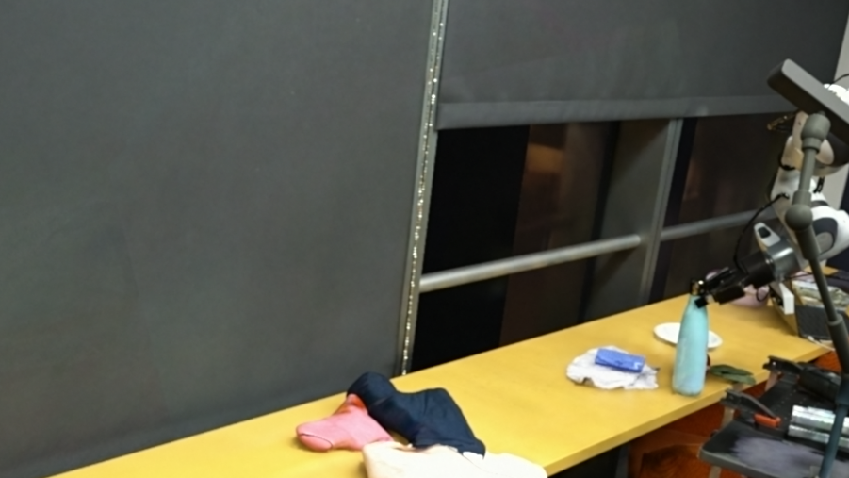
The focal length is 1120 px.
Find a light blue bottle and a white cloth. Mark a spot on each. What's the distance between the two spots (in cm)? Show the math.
Light blue bottle: at (689, 354), depth ≈ 243.9 cm
White cloth: at (578, 372), depth ≈ 252.6 cm
Offset across the image ≈ 23.6 cm
Depth offset = 252.6 − 243.9 = 8.7 cm
Straight-line distance = √(offset across the image² + depth offset²) = √(23.6² + 8.7²) = 25.2 cm
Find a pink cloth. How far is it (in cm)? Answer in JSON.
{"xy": [357, 425], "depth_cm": 205.1}
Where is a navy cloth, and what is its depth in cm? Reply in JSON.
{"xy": [380, 400], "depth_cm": 210.0}
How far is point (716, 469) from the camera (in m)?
1.984
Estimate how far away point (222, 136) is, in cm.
190.8
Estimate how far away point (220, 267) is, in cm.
199.6
